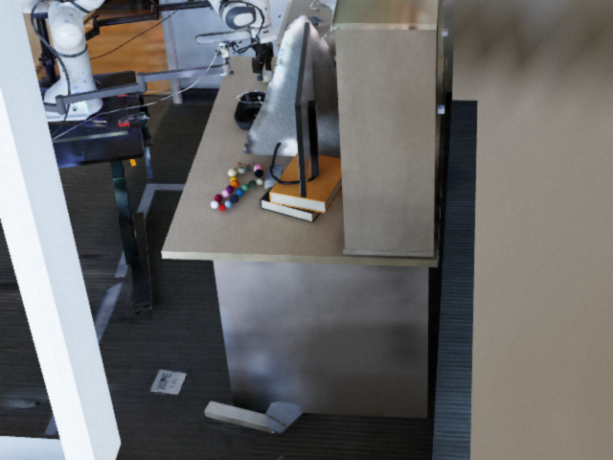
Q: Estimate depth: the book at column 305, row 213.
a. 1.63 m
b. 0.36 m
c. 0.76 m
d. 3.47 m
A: d
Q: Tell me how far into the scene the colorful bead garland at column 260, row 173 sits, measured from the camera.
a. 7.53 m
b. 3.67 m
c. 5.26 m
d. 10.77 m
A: b
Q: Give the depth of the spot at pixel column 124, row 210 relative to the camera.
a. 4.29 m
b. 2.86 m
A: a
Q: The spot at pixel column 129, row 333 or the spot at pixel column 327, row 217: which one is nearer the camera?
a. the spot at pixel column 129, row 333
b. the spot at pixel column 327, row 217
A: b
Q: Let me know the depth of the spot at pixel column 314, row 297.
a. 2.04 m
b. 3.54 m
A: b
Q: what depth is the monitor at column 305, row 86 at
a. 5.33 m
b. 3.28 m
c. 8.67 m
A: b
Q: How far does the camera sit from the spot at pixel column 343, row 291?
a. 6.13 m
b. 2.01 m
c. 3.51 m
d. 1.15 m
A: c
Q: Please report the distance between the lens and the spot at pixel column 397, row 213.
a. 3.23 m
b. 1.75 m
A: a
